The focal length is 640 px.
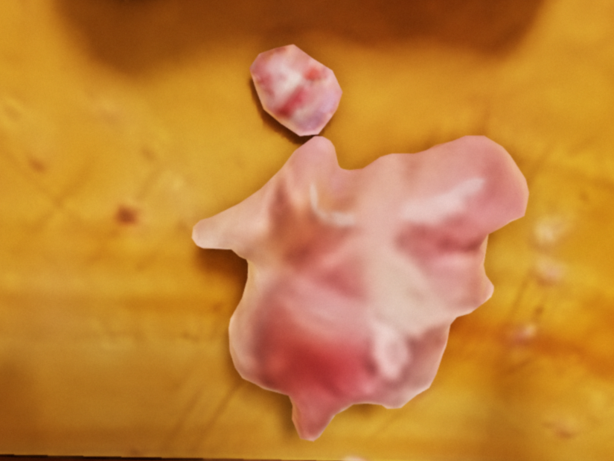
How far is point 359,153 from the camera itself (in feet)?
0.335

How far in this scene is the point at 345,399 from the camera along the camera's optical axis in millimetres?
98

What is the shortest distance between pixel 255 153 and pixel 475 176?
0.035 metres

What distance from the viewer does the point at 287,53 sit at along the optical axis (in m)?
0.093

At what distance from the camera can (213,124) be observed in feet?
0.332

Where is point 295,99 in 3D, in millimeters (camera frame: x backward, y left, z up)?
(-93, 2, 19)

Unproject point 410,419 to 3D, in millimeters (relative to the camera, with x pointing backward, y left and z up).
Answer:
(-120, -20, -36)

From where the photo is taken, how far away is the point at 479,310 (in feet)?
0.365

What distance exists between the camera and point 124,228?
108mm

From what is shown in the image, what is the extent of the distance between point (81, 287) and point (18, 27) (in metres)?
0.042

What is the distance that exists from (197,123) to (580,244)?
0.217ft

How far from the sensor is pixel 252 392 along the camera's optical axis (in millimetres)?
119

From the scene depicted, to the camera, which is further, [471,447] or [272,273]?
[471,447]

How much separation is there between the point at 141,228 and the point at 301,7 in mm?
44

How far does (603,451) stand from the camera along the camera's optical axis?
12.2cm

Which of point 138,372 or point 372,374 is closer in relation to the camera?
point 372,374

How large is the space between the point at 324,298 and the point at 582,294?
0.164 feet

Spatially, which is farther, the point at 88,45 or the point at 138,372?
the point at 138,372

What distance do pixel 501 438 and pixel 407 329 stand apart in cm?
4.4

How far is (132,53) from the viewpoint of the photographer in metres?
0.098

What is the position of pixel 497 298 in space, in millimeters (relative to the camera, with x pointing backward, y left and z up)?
(-110, -33, -12)
